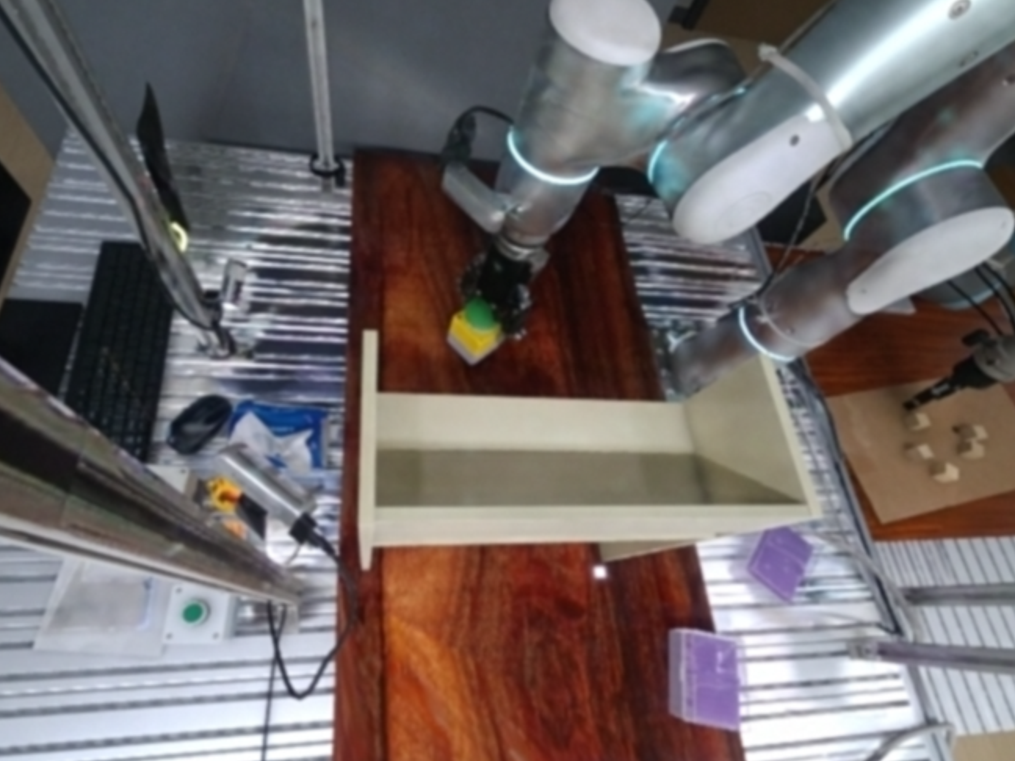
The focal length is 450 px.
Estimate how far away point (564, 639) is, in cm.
69.4
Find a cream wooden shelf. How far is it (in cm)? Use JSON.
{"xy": [455, 492], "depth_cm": 47.0}
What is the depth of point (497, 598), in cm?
69.9
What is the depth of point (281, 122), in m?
0.93
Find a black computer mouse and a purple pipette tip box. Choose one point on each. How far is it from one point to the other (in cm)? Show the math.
Black computer mouse: at (220, 412), depth: about 70.5 cm
Purple pipette tip box: at (707, 680), depth: about 64.7 cm
Offset in the image plane: about 82.7 cm
Depth offset = 70.5 - 64.7 = 5.8 cm
Straight-line distance = sqrt(offset in the image plane^2 + depth offset^2) = sqrt(82.7^2 + 5.8^2) = 82.9 cm
